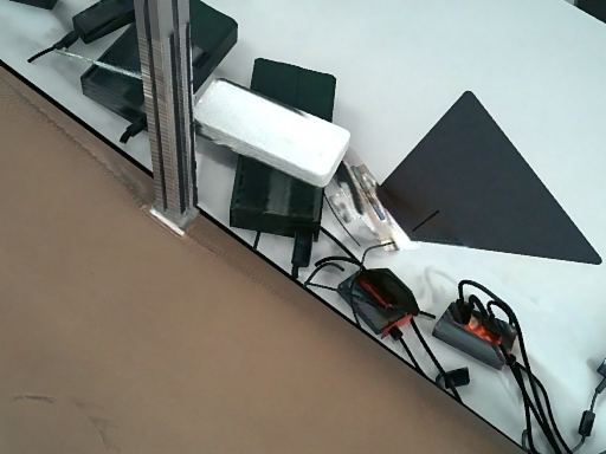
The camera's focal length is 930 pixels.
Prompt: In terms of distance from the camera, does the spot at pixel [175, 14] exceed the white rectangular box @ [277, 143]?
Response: no

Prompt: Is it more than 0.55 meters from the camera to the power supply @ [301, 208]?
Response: yes

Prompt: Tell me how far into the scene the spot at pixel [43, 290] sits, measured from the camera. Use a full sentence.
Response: The distance between the lens and the spot at pixel [43, 290] is 1.23 meters.

